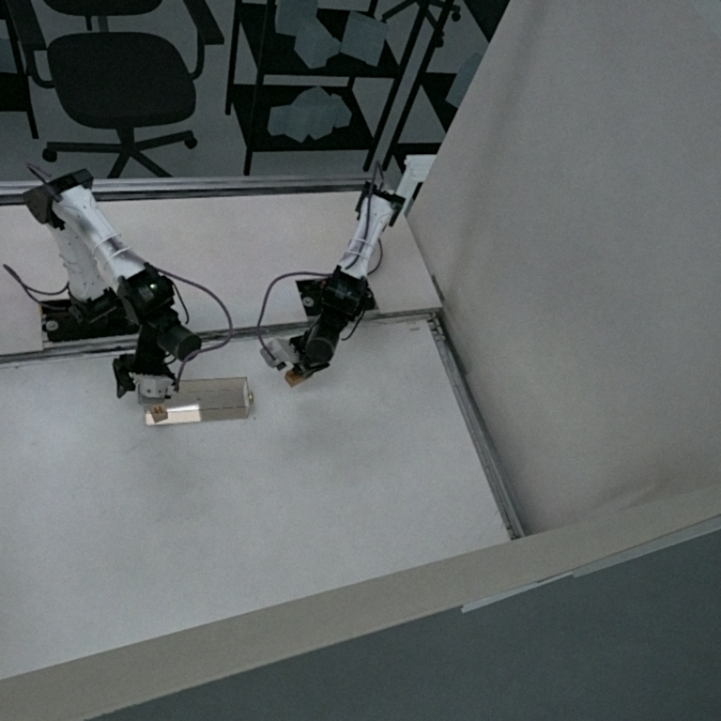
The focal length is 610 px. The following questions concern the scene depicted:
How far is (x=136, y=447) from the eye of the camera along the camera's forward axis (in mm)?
1311

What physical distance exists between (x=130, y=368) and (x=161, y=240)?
55.4cm

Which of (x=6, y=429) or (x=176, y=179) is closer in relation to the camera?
(x=6, y=429)

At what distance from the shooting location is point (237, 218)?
5.551ft

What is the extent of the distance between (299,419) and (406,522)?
0.340m

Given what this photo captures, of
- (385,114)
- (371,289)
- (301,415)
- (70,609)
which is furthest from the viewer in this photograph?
(385,114)

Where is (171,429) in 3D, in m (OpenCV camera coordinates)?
(-0.417, 0.152, 1.350)

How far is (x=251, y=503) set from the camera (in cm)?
131.6

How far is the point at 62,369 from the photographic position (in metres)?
1.352

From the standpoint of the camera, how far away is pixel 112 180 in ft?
5.431

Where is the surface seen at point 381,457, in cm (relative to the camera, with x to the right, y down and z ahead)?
(5.0, 23.0, 145.1)

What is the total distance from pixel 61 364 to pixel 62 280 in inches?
9.03

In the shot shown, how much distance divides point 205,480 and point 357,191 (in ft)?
3.436

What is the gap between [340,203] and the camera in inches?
71.80

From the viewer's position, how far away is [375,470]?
4.694 feet

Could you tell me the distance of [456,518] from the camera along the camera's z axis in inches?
56.11

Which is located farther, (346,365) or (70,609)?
(346,365)
